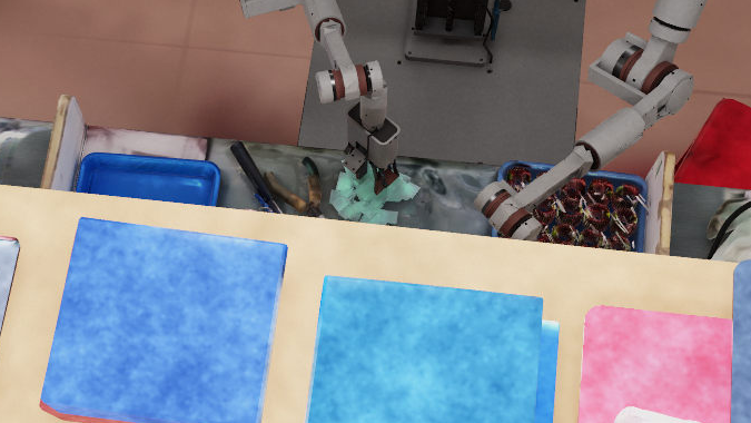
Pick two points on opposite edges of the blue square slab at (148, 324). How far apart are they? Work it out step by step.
Physical size ~ 24.6 cm
Edge pixels: (59, 313), (273, 341)
Size in the image = sqrt((273 - 59)**2 + (341 - 313)**2) = 216 px
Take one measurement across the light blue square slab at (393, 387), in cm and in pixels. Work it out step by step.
Physical size ~ 24.5 cm
Edge pixels: (310, 378), (536, 403)
Size in the image = sqrt((536 - 310)**2 + (403 - 378)**2) = 227 px
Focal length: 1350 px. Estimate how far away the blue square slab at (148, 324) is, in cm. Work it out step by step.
Distance = focal length * physical size / size in the image = 1350 * 24.6 / 216 = 153.8 cm
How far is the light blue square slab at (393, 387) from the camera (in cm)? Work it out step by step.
Distance = focal length * physical size / size in the image = 1350 * 24.5 / 227 = 145.7 cm
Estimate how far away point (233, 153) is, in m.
2.345
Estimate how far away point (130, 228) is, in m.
1.574
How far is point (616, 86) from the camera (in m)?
2.003
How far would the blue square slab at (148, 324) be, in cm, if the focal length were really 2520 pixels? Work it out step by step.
Distance = focal length * physical size / size in the image = 2520 * 24.6 / 216 = 287.0 cm
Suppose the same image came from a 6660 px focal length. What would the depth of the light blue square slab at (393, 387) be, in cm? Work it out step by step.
Distance = focal length * physical size / size in the image = 6660 * 24.5 / 227 = 718.8 cm
